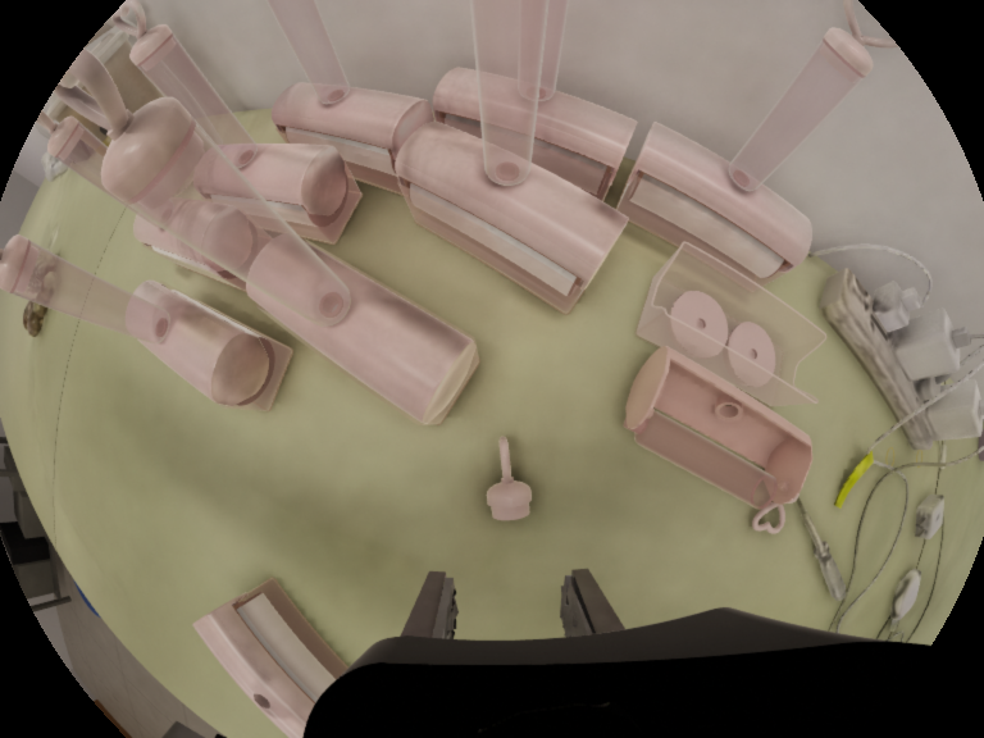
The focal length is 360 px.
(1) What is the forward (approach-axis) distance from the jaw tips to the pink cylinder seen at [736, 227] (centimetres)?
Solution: 8.2
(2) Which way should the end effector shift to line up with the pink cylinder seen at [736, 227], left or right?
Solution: right
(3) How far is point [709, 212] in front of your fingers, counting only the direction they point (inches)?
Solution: 3.3
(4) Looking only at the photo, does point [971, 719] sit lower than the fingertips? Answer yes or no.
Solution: Yes.
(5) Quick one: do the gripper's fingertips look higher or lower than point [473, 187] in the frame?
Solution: Lower.
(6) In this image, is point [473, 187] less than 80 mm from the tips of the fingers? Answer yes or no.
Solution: No.
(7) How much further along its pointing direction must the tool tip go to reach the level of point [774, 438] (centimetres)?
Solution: 9.0
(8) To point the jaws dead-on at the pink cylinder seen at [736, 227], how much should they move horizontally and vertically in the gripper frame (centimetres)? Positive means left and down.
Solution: (-13.4, -13.9)
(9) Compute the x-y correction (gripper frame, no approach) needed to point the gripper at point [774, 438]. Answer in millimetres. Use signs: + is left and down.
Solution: (-170, -15)
